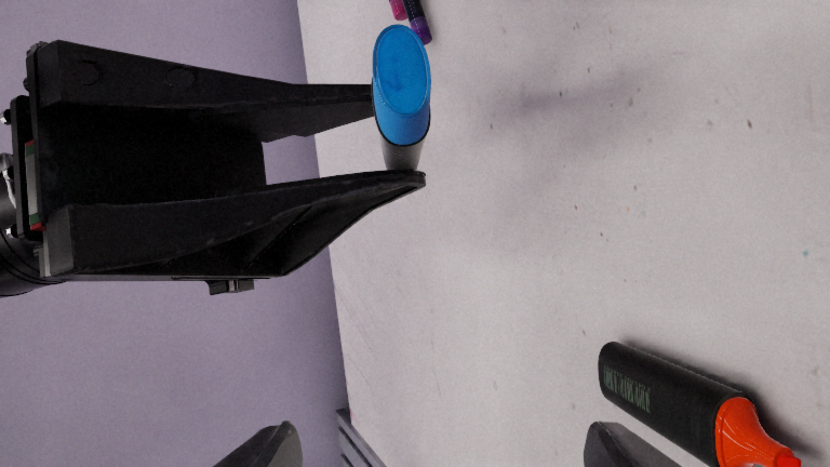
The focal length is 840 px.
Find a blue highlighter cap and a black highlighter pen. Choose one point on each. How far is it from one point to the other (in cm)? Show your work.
Blue highlighter cap: pixel (406, 89), depth ≈ 22.5 cm
Black highlighter pen: pixel (717, 407), depth ≈ 26.0 cm
Difference in the image plane ≈ 13.3 cm
Depth difference = 26.0 − 22.5 = 3.5 cm
Distance = √(difference in the image plane² + depth difference²) = √(13.3² + 3.5²) = 13.8 cm
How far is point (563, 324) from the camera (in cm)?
37.7
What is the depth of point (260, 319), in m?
0.828
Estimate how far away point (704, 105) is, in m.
0.266
